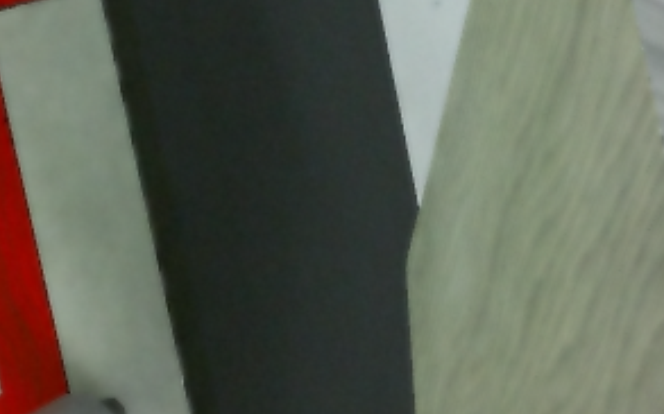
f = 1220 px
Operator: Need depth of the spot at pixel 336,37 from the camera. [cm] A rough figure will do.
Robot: About 40 centimetres from the camera.
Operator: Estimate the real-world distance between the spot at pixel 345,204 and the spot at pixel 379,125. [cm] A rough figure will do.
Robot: 4 centimetres or so.
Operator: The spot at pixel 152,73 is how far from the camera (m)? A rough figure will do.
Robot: Somewhere near 0.30 metres.
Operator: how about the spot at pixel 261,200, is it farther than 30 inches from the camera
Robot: Nope
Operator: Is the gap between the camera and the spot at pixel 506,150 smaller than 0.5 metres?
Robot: Yep
